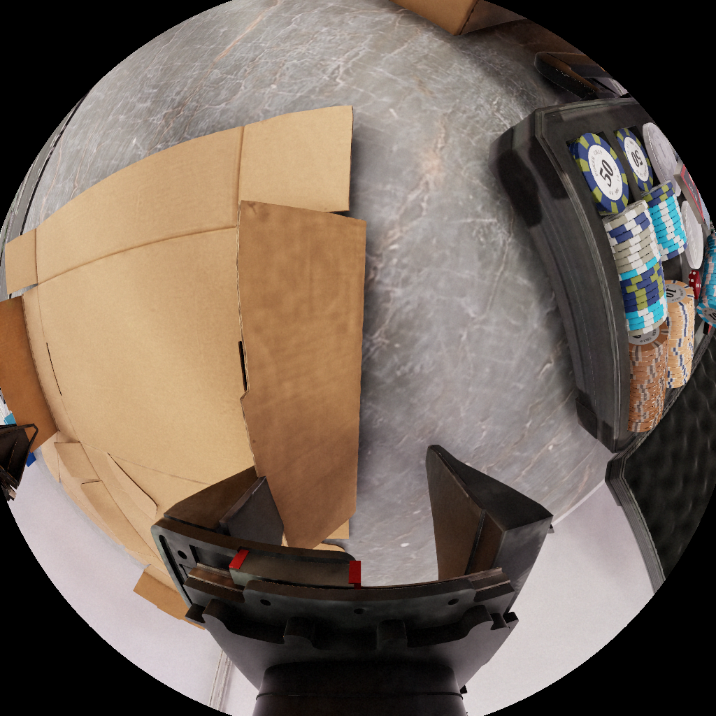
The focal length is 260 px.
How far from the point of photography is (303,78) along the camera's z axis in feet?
0.28

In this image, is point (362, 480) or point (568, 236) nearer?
point (568, 236)

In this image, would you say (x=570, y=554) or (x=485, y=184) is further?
(x=570, y=554)

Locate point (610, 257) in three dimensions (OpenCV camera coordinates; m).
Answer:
(0.110, -0.044, 0.070)

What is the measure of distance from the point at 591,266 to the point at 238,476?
6.61 inches

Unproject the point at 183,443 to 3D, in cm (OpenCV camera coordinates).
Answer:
(-12.8, 6.3, 15.5)

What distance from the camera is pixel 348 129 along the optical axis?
0.274 ft

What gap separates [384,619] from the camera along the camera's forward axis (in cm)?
3.6

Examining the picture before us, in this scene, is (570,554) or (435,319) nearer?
(435,319)

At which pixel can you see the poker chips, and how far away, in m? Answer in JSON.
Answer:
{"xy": [600, 187], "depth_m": 0.059}

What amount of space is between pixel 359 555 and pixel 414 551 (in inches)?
2.14

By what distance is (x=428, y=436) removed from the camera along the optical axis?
0.16 meters

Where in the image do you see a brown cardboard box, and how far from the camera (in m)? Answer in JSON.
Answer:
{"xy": [223, 203], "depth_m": 0.104}

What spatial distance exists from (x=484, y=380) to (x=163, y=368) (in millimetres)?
200

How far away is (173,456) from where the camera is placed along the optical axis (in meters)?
0.16

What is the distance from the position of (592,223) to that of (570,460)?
0.694ft

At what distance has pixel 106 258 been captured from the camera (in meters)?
0.11

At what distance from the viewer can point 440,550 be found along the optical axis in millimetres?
91

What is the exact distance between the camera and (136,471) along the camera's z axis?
171 mm
